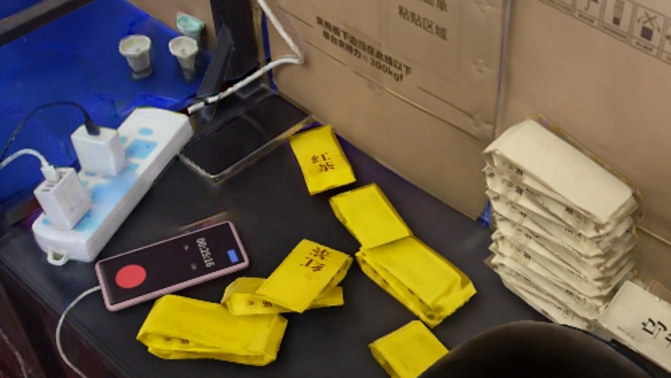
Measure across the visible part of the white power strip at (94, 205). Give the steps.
Actual size ≈ 24.4 cm
Opposite edges: (46, 259), (178, 112)
Size in the image = √((178 - 46)² + (259 - 112)²) = 198 px
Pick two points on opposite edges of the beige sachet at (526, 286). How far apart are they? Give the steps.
Actual size ≈ 14.0 cm
Opposite edges: (483, 260), (594, 329)
Size in the image = √((594 - 483)² + (329 - 260)²) = 131 px
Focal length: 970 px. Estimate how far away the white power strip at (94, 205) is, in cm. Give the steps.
Distance from the camera = focal length · actual size / size in the image = 970 · 24.4 / 198 = 119.5 cm
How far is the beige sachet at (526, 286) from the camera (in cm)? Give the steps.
Distance from the camera = focal length · actual size / size in the image = 970 · 14.0 / 131 = 103.7 cm
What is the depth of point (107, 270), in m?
1.06
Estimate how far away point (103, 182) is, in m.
1.12
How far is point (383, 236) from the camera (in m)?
1.06
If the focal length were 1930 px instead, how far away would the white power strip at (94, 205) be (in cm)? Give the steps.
Distance from the camera = focal length · actual size / size in the image = 1930 · 24.4 / 198 = 237.8 cm
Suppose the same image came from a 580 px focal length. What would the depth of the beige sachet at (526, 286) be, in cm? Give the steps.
Distance from the camera = focal length · actual size / size in the image = 580 · 14.0 / 131 = 62.0 cm
